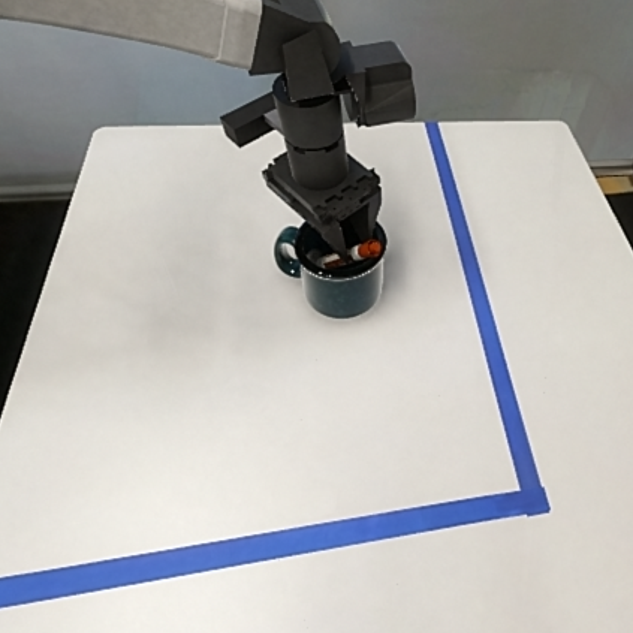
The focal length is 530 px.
**I want to know how far the point at <573, 502> is from the camera. Measure in inches.**
Roughly 20.3 inches

**What's the length of the vector from the point at <605, 614> to the point at <573, 502> in inches?**
Roughly 3.9 inches

**How far is the point at <615, 521> from the point at <309, 295> in inches?**
Roughly 16.2 inches

**Which has the lower depth value, the point at <605, 614> or the point at <309, 295>?**
The point at <605, 614>

**Which is farther out, the point at <264, 491> or the point at <301, 106>?**
The point at <264, 491>

**Please compute the straight-line distance between the point at <301, 106> and the point at <157, 603>. Measure in inches.**
Roughly 17.1 inches

**Depth estimate for the point at <157, 603>, please. Measure in inches.**
Roughly 20.8 inches

**Need depth of the point at <615, 521> from the camera. Measure in inches.**
Roughly 19.7 inches

